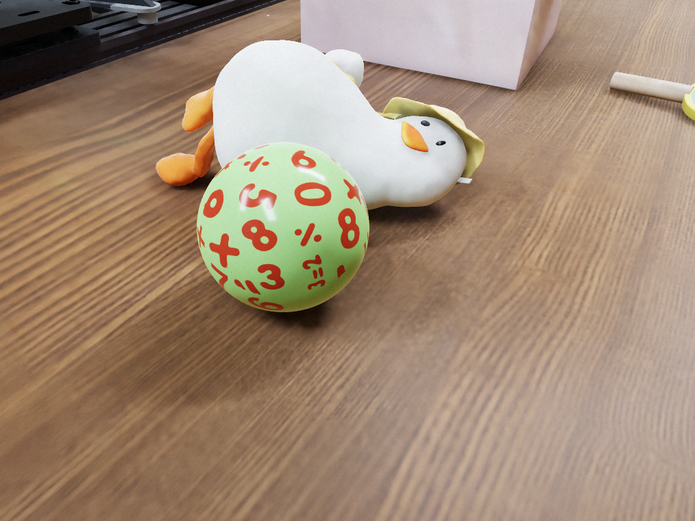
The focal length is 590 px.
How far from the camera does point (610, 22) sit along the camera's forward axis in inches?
24.95

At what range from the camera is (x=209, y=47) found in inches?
19.91

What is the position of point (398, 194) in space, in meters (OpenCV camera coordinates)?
(0.024, -0.031, 0.279)

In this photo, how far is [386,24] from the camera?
467 mm

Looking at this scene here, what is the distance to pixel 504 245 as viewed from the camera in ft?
0.937

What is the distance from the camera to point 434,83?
46.0 cm

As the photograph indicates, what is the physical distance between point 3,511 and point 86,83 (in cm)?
34.2

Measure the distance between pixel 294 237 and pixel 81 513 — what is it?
0.103 m

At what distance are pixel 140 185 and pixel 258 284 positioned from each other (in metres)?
0.144

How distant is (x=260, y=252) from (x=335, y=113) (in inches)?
3.77

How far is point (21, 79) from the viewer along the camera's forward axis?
0.407m

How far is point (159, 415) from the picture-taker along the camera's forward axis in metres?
0.196

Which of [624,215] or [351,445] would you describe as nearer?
[351,445]

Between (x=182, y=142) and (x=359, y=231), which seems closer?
(x=359, y=231)

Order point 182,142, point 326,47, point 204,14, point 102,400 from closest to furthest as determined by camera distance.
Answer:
point 102,400, point 182,142, point 326,47, point 204,14

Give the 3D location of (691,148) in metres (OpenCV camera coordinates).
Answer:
(0.225, -0.073, 0.385)

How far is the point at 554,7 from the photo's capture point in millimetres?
527
